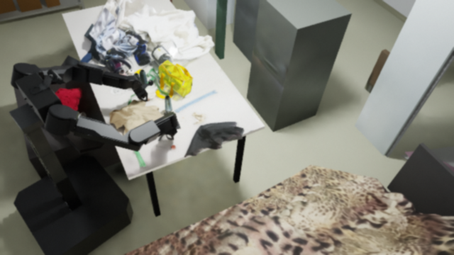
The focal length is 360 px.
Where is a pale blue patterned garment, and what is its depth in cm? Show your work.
Location: (103, 35)
Opposite edges: (94, 24), (127, 57)
Span in the image = √((127 - 94)² + (57 - 24)²) = 47 px
True span ≈ 37.3 cm
Distance = focal length · true span / span in the image = 360 · 37.3 / 47 = 285.7 cm
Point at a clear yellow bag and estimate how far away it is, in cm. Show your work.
Location: (182, 88)
Opposite edges: (160, 79), (192, 77)
Span in the image = √((192 - 160)² + (79 - 77)²) = 32 px
True span ≈ 22.5 cm
Distance = focal length · true span / span in the image = 360 · 22.5 / 32 = 253.1 cm
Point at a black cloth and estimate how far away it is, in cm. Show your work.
Location: (229, 130)
Opposite edges: (190, 143), (241, 127)
Span in the image = √((241 - 190)² + (143 - 127)²) = 53 px
True span ≈ 33.9 cm
Distance = focal length · true span / span in the image = 360 · 33.9 / 53 = 230.3 cm
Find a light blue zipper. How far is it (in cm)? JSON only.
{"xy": [197, 100], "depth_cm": 248.2}
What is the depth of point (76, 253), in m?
2.369
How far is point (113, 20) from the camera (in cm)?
278.1
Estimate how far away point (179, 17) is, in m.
3.001
